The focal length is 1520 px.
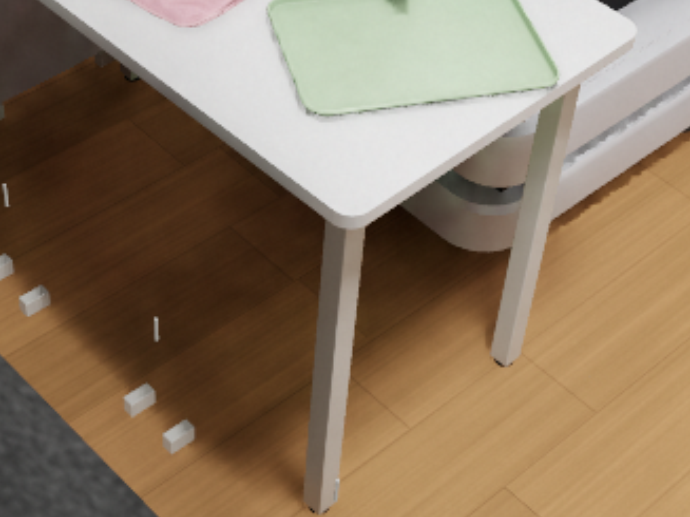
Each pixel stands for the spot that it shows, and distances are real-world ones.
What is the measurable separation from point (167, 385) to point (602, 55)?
97.9 cm

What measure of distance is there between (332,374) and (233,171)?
2.995ft

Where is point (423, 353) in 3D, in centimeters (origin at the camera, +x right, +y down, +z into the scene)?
(14.1, 17.1, 274.8)

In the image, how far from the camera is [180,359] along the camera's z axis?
270.1cm

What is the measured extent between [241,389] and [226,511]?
254 mm

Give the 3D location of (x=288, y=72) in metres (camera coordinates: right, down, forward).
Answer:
(-0.079, -0.256, 2.096)

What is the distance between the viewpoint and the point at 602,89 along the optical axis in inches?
108.55

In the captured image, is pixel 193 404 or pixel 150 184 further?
pixel 150 184

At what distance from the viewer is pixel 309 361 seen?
2717 mm

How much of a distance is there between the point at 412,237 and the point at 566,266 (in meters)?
0.302

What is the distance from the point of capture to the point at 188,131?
3.120 metres

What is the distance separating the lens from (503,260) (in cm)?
292.4

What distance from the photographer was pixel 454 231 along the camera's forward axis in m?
2.808

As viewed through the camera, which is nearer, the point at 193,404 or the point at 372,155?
the point at 372,155

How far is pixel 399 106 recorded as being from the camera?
2.058 m

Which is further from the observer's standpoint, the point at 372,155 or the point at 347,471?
the point at 347,471

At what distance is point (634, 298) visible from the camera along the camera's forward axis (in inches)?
113.27
